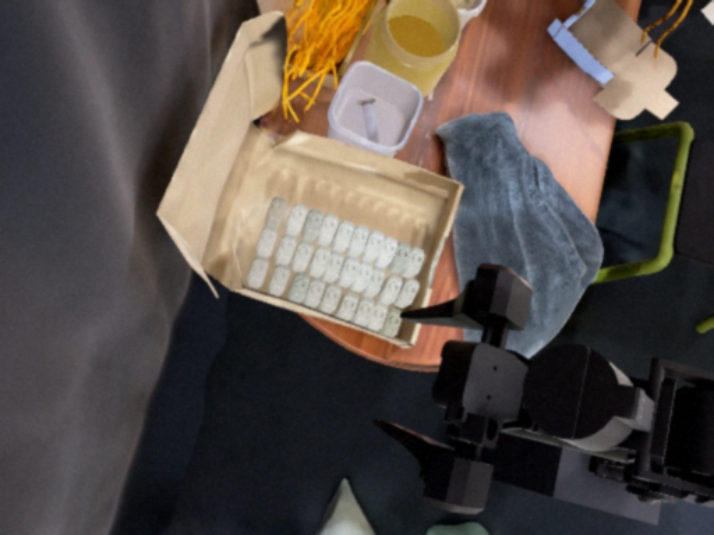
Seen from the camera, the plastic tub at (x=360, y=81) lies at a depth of 94.0 cm.
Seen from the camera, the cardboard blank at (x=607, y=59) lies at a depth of 102.6 cm.
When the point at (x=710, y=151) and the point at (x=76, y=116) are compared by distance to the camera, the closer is the point at (x=76, y=116).
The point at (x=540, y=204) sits 94.5 cm from the camera.
